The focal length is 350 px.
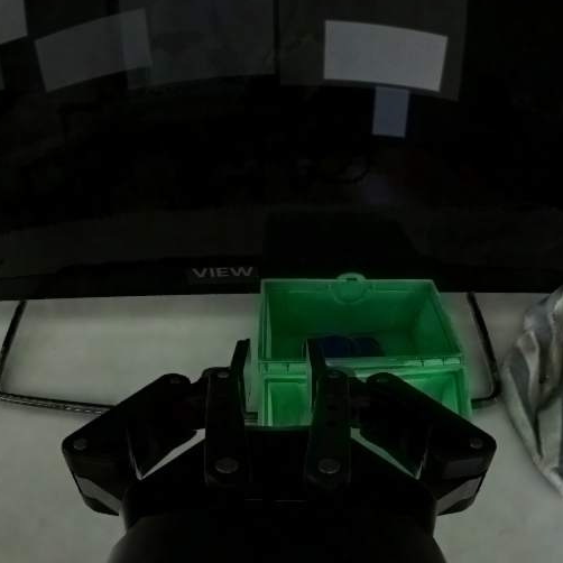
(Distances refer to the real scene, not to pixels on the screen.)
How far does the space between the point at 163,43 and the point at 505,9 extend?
21.4 cm

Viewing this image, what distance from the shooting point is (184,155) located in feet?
0.70

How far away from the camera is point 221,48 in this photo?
0.17 m

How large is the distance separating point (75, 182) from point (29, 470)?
22.6 centimetres

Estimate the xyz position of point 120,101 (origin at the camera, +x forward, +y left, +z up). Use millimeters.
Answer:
(186, 102, 118)

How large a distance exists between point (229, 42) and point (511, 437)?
0.34 meters

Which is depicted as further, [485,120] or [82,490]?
[485,120]

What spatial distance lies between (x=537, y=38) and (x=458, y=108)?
8.7 centimetres

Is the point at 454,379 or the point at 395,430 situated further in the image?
the point at 454,379

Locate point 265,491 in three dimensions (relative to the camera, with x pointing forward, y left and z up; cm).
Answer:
(7.5, 0.4, -5.2)

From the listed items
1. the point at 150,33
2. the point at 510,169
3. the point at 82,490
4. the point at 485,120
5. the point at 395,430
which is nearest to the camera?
the point at 82,490

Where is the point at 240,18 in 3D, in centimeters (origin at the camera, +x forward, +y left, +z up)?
(16.0, 2.3, 15.2)

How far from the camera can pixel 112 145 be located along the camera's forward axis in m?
0.20

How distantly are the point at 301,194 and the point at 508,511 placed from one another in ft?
0.89

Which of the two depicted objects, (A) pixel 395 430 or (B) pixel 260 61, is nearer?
(A) pixel 395 430

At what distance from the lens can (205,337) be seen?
30.0 cm

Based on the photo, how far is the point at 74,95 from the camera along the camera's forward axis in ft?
0.59

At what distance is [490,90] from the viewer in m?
0.18

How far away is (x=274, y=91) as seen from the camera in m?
0.19

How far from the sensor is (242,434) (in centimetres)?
8.9

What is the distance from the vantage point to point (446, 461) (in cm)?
7.9

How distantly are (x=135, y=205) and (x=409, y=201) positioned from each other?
0.20m

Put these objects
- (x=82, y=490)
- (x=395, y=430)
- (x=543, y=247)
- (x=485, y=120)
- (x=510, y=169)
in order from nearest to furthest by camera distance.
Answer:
(x=82, y=490), (x=395, y=430), (x=485, y=120), (x=510, y=169), (x=543, y=247)
